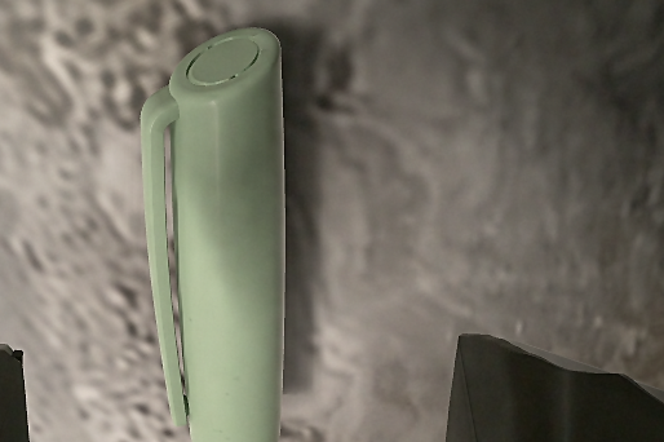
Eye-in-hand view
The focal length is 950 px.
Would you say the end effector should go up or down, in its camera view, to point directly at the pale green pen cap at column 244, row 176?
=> Up.
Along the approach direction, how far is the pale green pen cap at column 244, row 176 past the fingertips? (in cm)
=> About 2.9 cm.
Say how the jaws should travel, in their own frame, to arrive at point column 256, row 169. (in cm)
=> 0.1 cm right, 1.2 cm up and 2.9 cm forward.
